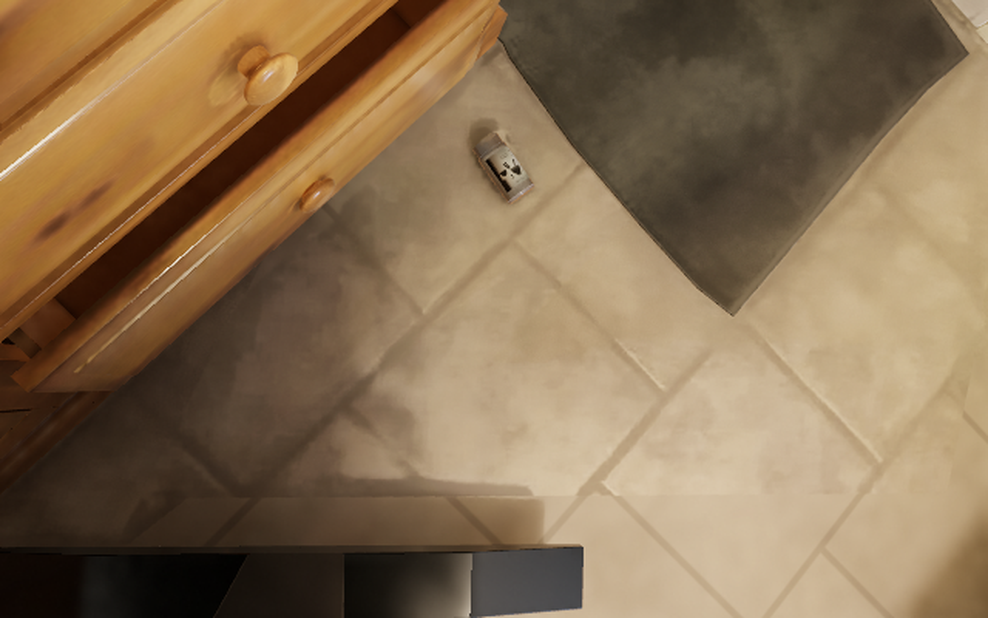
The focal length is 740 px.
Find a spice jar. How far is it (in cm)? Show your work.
Position in the image: (513, 178)
Endpoints: (483, 139), (523, 196)
Span in pixels = √((523 - 483)² + (196 - 139)²) = 70 px
Physical span ≈ 9.1 cm
Depth = focal length · physical span / span in pixels = 740 · 9.1 / 70 = 96.2 cm
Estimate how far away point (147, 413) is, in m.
0.89
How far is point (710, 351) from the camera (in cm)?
104.2
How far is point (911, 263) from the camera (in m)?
1.12
